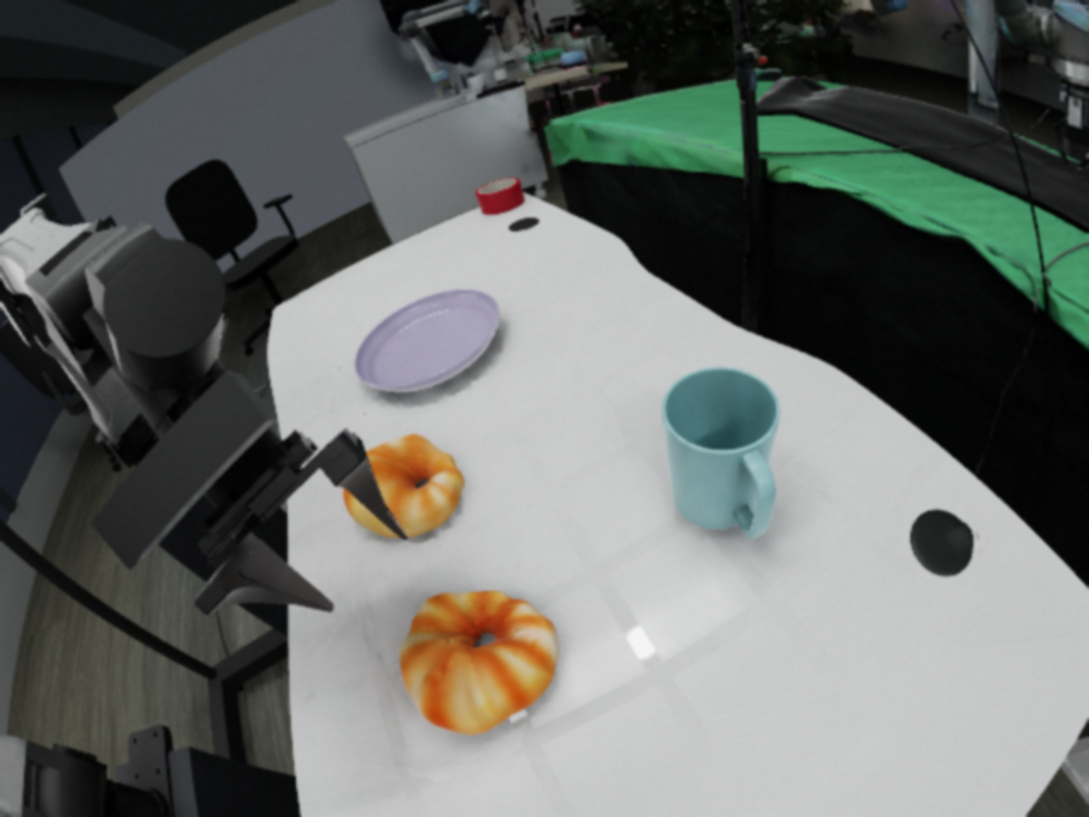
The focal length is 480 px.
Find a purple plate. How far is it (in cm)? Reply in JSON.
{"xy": [397, 354], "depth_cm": 60.5}
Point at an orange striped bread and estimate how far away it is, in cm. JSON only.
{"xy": [450, 656], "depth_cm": 26.5}
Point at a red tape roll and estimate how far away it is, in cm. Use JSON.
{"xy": [489, 196], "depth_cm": 88.3}
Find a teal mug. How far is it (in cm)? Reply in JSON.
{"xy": [744, 414], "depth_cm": 32.6}
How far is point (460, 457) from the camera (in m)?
0.45
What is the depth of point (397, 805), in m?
0.23
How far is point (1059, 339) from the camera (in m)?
0.28
